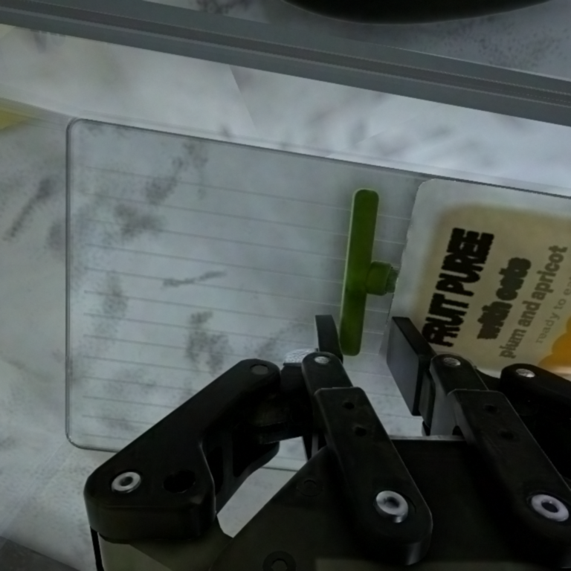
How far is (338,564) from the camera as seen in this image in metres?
0.06

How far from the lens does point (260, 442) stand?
11.6 centimetres

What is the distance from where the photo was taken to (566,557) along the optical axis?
0.06 m

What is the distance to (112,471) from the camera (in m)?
0.08

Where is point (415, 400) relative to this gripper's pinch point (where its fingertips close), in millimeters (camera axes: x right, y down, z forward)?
(12, 16, -34)

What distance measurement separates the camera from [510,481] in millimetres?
71

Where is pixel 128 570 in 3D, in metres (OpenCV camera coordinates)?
(-0.028, 0.051, 0.074)

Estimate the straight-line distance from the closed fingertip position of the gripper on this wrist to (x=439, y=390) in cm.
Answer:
5.8

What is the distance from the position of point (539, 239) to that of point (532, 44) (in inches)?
2.86

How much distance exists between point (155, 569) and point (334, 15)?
13.7 centimetres

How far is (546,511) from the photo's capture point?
0.07 metres

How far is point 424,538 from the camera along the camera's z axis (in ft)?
0.20

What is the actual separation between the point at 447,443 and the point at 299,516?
0.04 metres

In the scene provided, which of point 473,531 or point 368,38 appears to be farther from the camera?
point 368,38

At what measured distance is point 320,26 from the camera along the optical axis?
0.14m

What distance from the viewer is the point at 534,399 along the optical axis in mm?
109

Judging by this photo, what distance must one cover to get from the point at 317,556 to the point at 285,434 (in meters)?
0.05

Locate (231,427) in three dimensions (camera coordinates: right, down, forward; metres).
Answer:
(-0.013, 0.035, 0.100)

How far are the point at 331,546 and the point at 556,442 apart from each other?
8.3cm

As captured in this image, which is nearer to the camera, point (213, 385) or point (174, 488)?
point (174, 488)

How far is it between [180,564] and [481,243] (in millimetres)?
128

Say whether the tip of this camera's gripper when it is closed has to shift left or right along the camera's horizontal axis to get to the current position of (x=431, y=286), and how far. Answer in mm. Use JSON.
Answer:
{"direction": "right", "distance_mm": 25}

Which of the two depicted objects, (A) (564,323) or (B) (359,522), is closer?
(B) (359,522)

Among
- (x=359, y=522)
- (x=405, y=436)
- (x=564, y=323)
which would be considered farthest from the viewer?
(x=564, y=323)

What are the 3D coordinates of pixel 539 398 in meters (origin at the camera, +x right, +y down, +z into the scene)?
(0.067, 0.030, 0.108)

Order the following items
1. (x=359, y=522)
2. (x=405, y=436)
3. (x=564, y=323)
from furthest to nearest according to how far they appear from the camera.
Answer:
(x=564, y=323) > (x=405, y=436) > (x=359, y=522)

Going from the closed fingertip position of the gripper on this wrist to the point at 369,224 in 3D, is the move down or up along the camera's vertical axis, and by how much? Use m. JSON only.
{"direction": "up", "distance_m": 0.044}
